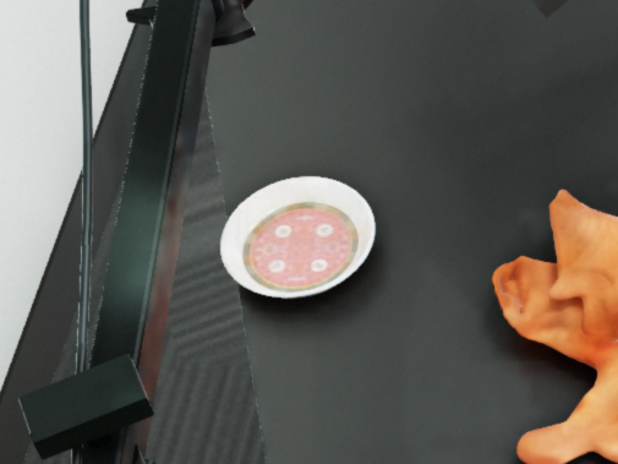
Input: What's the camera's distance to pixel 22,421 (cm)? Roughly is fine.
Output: Relative to the camera, pixel 22,421 sits at a depth of 209 cm.
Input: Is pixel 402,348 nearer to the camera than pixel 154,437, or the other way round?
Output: The nearer to the camera, of pixel 154,437 and pixel 402,348, is pixel 402,348.
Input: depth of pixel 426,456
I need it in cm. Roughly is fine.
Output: In camera coordinates, pixel 426,456 has a depth of 101 cm.
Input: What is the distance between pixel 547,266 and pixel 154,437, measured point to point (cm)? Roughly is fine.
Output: Pixel 547,266 and pixel 154,437 are 110 cm apart.
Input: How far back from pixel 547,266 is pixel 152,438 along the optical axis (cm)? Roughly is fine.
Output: Along the optical axis, pixel 152,438 is offset behind pixel 547,266 by 105 cm.
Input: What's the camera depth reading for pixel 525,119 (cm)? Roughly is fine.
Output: Pixel 525,119 has a depth from the camera of 115 cm.
